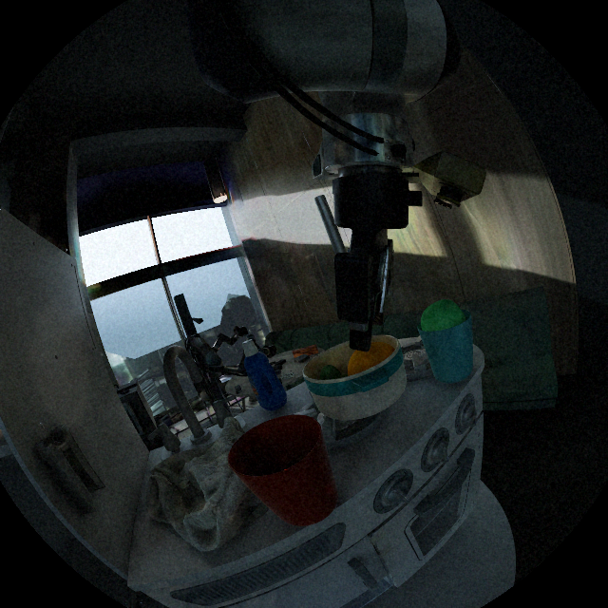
### distance from camera to the red cup at (288, 487)?
approx. 126 millimeters

### Could you figure out which of the teal cup at (451, 344) and the blue bottle at (274, 394) is farther away?
the blue bottle

### What is the depth value of the spot at pixel (549, 377)?
approx. 850 millimeters

### which is deeper the spot at pixel (230, 554) or the spot at pixel (387, 450)
the spot at pixel (387, 450)

### Please tell me the depth of the spot at pixel (174, 356) as seen from the camera.
approx. 331 millimeters

### Is the spot at pixel (86, 342) in front of the spot at pixel (68, 378), as seen from the camera? (yes/no)
no

### Where along the depth axis is the spot at pixel (259, 96), counting from the camera?
approx. 121 millimeters

